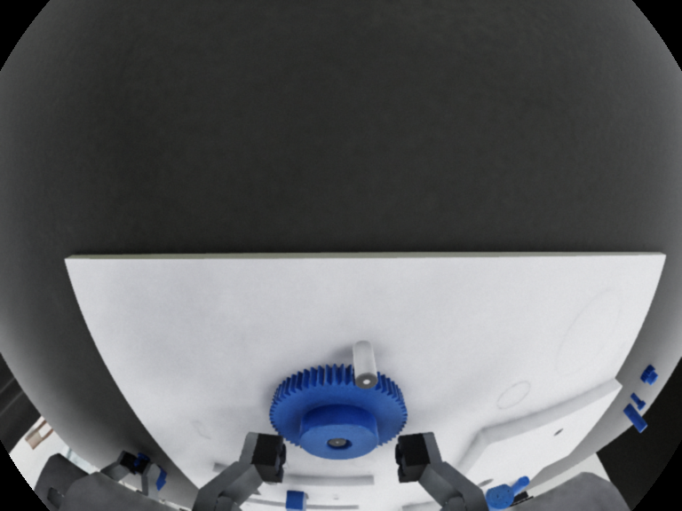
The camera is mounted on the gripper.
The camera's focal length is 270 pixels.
If I'm the end effector, what's the offset to the big blue round gear at (x=313, y=412) from my fingertips?
left by 11 mm, up by 15 mm and forward by 6 mm

What's the straight-line gap from fingertip to the point at (x=83, y=382)?
A. 110 mm
B. 219 mm
C. 55 mm
B

lateral/vertical alignment correction for the point at (x=563, y=197)
A. left by 96 mm and up by 104 mm
B. right by 96 mm and up by 104 mm
C. right by 96 mm and down by 104 mm
D. left by 96 mm and down by 104 mm
B

What lateral offset separates the point at (x=239, y=19) from the gripper's fingertips?
A. right by 36 mm
B. left by 36 mm
B

My camera shows the point at (x=239, y=19); should I move up or down in this frame to point straight at it?
A. down
B. up
B

How much further along its pointing direction must the tool tip go to reach the level of the point at (x=239, y=19)?
A. 21 mm
B. 32 mm
A

